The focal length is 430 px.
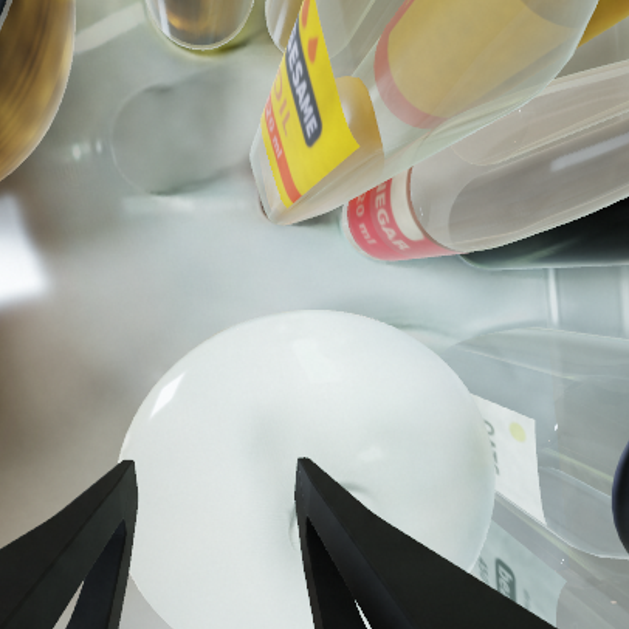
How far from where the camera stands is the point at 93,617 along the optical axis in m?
0.07

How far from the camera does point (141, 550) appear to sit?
0.17 metres

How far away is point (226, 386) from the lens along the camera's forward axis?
171 millimetres

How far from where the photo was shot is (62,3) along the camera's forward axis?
0.18 meters

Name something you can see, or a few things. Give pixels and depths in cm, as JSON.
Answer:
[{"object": "yellow label bottle", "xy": [383, 16], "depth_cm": 10.8}]

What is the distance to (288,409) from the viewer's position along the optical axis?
17.5 cm

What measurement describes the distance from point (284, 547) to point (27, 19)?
0.797 ft

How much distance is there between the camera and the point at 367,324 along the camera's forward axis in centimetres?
19.0

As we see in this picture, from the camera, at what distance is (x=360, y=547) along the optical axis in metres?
0.07

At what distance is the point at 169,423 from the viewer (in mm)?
166

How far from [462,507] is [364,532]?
6.08 inches

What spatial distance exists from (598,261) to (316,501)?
0.679 ft

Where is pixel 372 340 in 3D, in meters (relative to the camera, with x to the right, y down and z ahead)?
(0.018, 0.013, 0.190)

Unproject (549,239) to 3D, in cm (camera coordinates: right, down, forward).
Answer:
(10.5, -3.4, 24.7)
